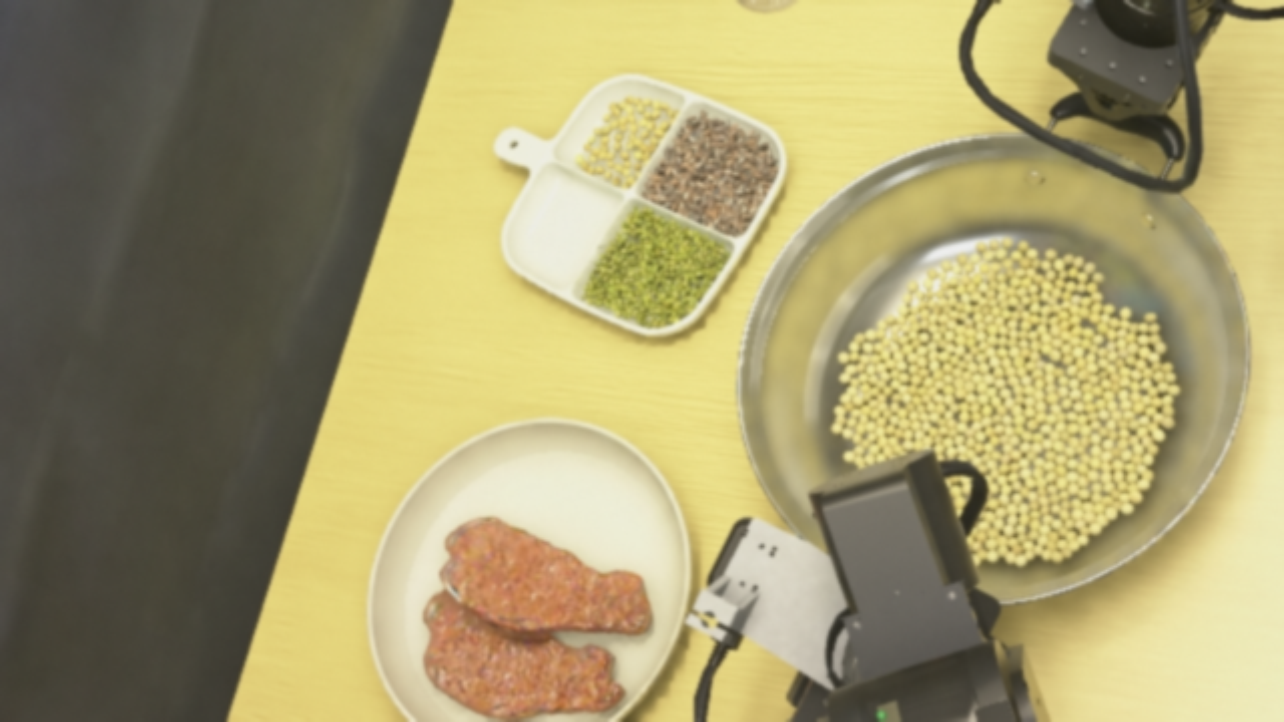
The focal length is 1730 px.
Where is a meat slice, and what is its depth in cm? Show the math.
Location: (512, 594)
Edge pixels: (526, 635), (561, 549)
Size in pixels = sqrt((561 - 526)**2 + (635 - 549)**2) = 93 px
Physical size ~ 5.7 cm
Distance = focal length * physical size / size in pixels = 1730 * 5.7 / 93 = 106.0 cm
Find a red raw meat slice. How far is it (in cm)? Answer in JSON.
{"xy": [564, 680], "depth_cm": 102.1}
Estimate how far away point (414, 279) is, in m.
1.192
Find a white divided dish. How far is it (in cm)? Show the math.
Location: (661, 221)
Edge pixels: (568, 302), (677, 86)
Size in pixels = sqrt((677 - 568)**2 + (302 - 86)**2) = 242 px
Physical size ~ 16.5 cm
Distance = focal length * physical size / size in pixels = 1730 * 16.5 / 242 = 118.0 cm
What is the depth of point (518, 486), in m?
1.096
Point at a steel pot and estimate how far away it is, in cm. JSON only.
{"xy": [937, 199], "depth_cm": 102.2}
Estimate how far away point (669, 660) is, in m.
0.993
